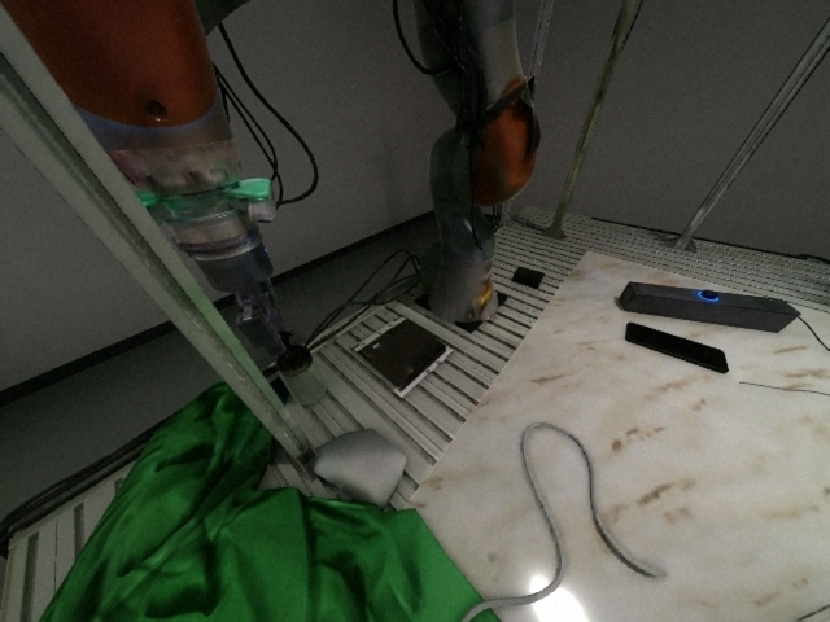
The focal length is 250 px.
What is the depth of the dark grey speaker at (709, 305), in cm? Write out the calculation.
True span ≈ 7.9 cm
Opposite edges: (707, 322), (712, 290)
Apparent span = √((712 - 707)² + (322 - 290)²) = 32 px
Distance from the camera = focal length · true span / apparent span = 250 · 7.9 / 32 = 61.7 cm
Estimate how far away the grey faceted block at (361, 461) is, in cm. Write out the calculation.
True span ≈ 13.4 cm
Opposite edges: (329, 440), (397, 486)
Apparent span = √((397 - 329)² + (486 - 440)²) = 82 px
Distance from the camera = focal length · true span / apparent span = 250 · 13.4 / 82 = 40.9 cm
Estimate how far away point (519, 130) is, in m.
0.382
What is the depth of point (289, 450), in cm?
37.0
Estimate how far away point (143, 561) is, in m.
0.297
